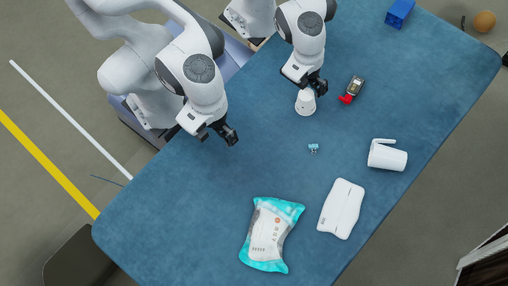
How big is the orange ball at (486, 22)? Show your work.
True size ≈ 10.7 cm
Edges: (477, 13), (492, 28)
Size in pixels = √((492 − 477)² + (28 − 13)²) = 21 px
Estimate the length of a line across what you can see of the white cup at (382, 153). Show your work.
True size ≈ 12.6 cm
Edges: (369, 151), (407, 157)
Size in pixels = √((407 − 369)² + (157 − 151)²) = 38 px
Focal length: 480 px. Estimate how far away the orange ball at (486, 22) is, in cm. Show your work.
Distance from the camera = focal length × true size ÷ size in pixels = 480 × 10.7 ÷ 21 = 244.6 cm
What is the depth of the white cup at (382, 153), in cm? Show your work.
Distance from the camera = focal length × true size ÷ size in pixels = 480 × 12.6 ÷ 38 = 159.2 cm
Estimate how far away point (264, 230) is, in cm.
148.6
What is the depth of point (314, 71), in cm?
141.4
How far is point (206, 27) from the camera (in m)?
1.102
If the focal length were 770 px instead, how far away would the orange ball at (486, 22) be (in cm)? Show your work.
Distance from the camera = focal length × true size ÷ size in pixels = 770 × 10.7 ÷ 21 = 392.3 cm
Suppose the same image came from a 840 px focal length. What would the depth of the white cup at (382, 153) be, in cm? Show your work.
Distance from the camera = focal length × true size ÷ size in pixels = 840 × 12.6 ÷ 38 = 278.5 cm
